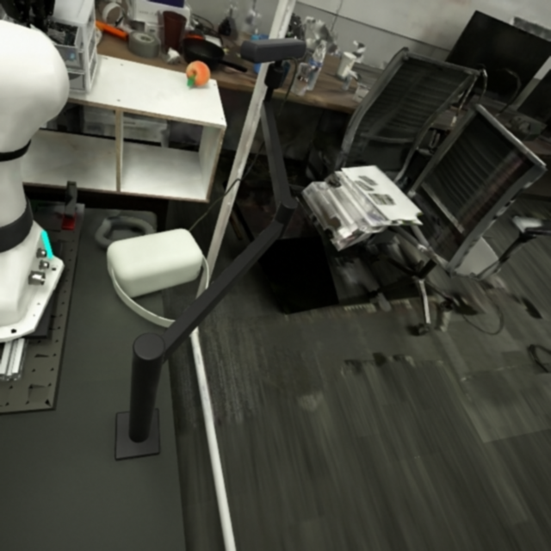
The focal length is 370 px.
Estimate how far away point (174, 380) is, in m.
1.463
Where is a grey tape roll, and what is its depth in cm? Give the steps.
Location: (147, 46)
Edges: (129, 44), (160, 44)
Apparent span = 160 − 129 = 31 px
Physical span ≈ 11.7 cm
Distance = focal length × physical span / apparent span = 370 × 11.7 / 31 = 139.6 cm
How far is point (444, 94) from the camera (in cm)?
172.6
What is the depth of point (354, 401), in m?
1.650
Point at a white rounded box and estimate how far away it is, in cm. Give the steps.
Location: (136, 272)
Edges: (117, 292), (180, 229)
Apparent span = √((180 − 117)² + (292 − 229)²) = 89 px
Physical span ≈ 17.7 cm
Distance = focal length × physical span / apparent span = 370 × 17.7 / 89 = 73.6 cm
